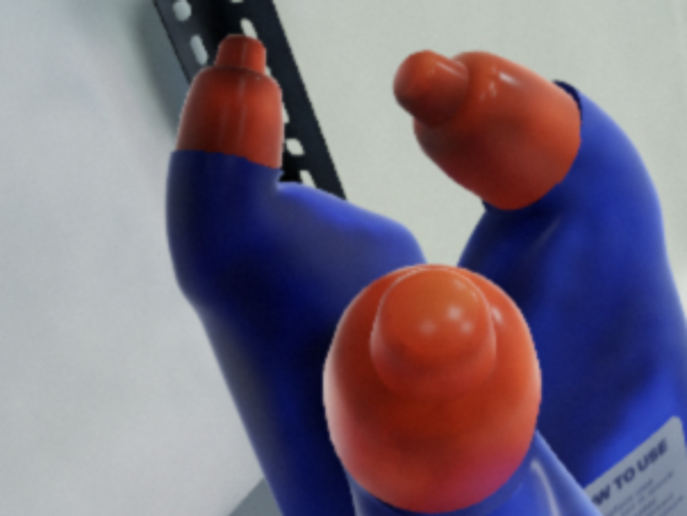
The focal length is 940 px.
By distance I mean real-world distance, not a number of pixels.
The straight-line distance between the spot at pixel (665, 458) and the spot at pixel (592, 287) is 2.2 in.
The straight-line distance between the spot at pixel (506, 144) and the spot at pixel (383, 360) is 3.9 in.
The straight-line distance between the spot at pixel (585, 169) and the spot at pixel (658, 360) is 2.1 in.
